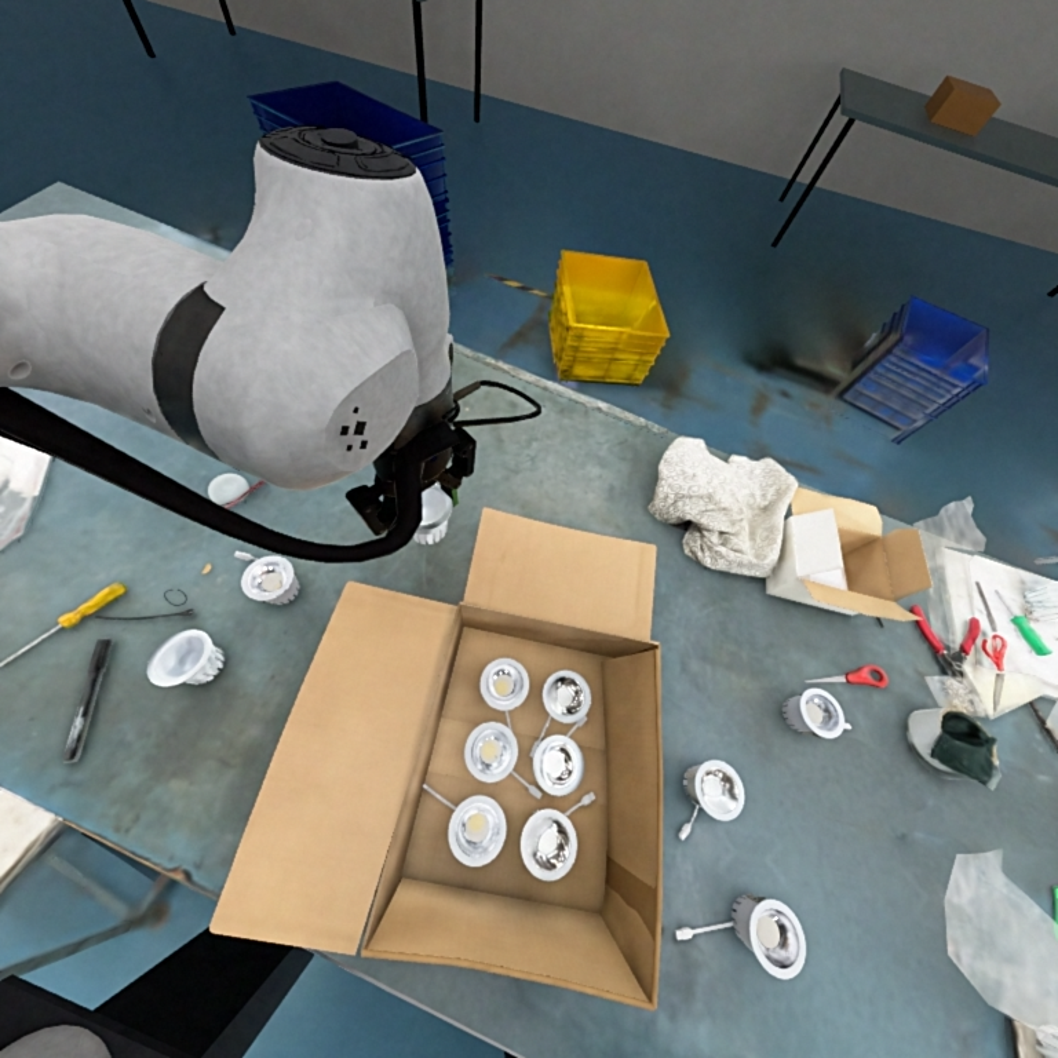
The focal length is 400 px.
**Edge to edge, how wide is the patterned cloth at (715, 510)?**
23.0 cm

**Let me know the depth of the patterned cloth at (715, 510).**
70.0 cm

**How far from the camera would you say the small carton at (820, 525) is?**
66.8 cm

**If you stretched a string from the patterned cloth at (715, 510) straight to the cup at (948, 729), how long would it be?**
45.4 cm

